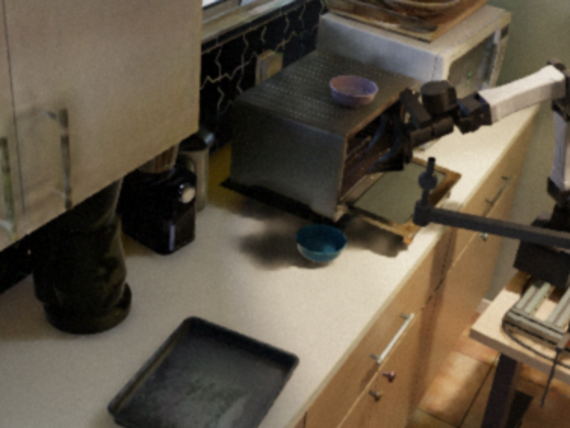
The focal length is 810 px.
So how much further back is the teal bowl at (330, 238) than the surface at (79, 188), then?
Approximately 2.4 ft
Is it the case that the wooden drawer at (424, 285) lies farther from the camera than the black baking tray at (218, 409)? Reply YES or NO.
YES
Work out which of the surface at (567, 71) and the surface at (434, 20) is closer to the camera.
The surface at (567, 71)
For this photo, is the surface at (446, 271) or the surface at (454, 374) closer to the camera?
The surface at (446, 271)
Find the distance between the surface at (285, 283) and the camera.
Approximately 5.7 ft
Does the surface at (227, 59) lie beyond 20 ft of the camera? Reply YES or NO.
NO
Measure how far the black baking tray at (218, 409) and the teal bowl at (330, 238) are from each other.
Approximately 1.9 ft
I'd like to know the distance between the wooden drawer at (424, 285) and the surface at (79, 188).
Approximately 3.7 ft
